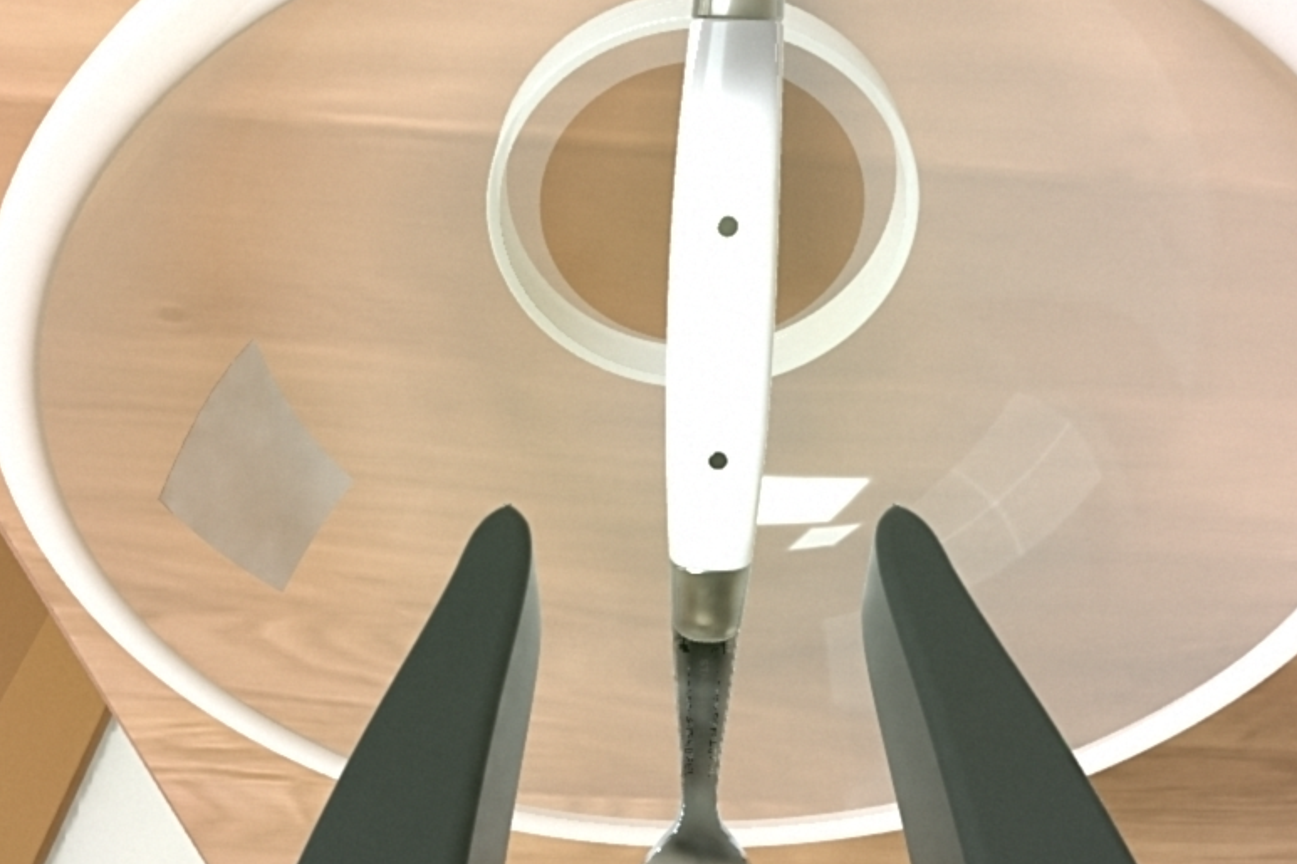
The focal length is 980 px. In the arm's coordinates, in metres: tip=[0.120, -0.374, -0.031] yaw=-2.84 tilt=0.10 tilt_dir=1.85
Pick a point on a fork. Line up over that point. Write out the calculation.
Fork: at (702, 430)
Where the gripper would land: (690, 467)
Gap right in the picture: about 0.002 m
Gap up in the picture: about 0.006 m
Picture right, in the arm's axes = (cos(yaw), sin(yaw)) = (cos(-2.84), sin(-2.84)) = (-0.955, -0.297)
Picture up, in the arm's axes = (-sin(yaw), cos(yaw)) = (0.297, -0.955)
Move = gap right * picture right + gap up * picture up = 0.002 * (-0.955, -0.297) + 0.006 * (0.297, -0.955) = (0.000, -0.006) m
New position = tip + move = (0.120, -0.374) + (0.000, -0.006) = (0.120, -0.380) m
Length of the move = sqrt(0.000^2 + (-0.006)^2) = 0.006 m
Lined up to begin with (within 0.02 m)? 0.006 < 0.02, so yes
